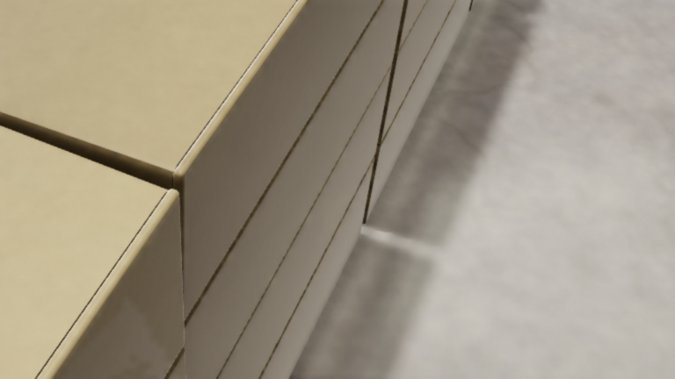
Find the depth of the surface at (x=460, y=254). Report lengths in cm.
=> about 45.4 centimetres
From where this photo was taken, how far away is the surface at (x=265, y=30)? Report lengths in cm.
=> about 23.2 centimetres
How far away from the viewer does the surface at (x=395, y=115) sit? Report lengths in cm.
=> about 44.1 centimetres
